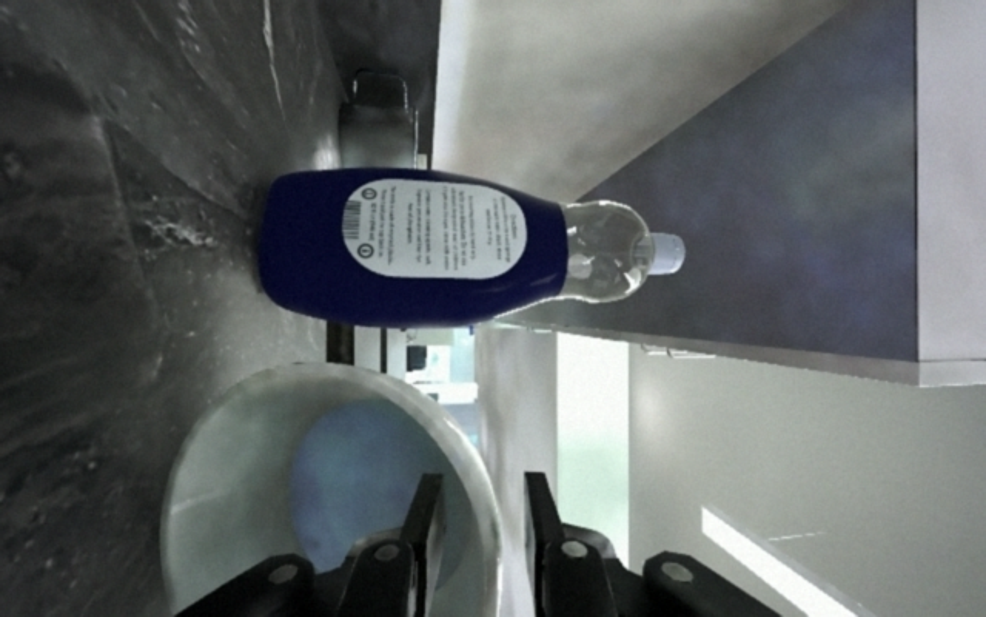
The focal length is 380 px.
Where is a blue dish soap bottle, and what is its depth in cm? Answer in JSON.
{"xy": [328, 270], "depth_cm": 20.2}
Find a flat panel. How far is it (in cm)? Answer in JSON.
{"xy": [826, 363], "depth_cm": 35.1}
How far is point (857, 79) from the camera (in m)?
0.326
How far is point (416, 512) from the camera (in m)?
0.099
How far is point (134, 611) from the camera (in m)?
0.118
